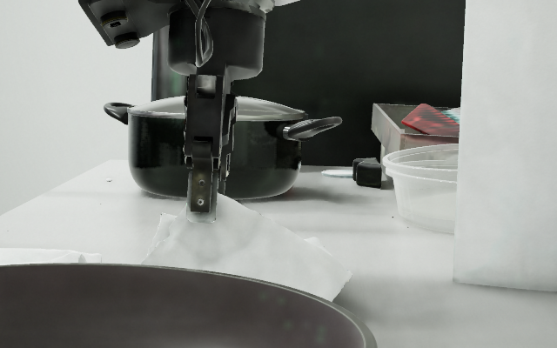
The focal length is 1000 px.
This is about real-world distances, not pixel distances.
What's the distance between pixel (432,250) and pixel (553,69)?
around 0.257 metres
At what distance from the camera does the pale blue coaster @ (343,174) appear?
around 1.615 metres
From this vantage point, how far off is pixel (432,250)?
around 1.012 metres
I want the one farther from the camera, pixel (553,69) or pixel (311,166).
pixel (311,166)
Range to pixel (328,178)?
around 1.576 metres
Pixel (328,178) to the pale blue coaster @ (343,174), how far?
around 0.047 metres
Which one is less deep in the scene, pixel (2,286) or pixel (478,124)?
pixel (2,286)
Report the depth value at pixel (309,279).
around 0.729 metres
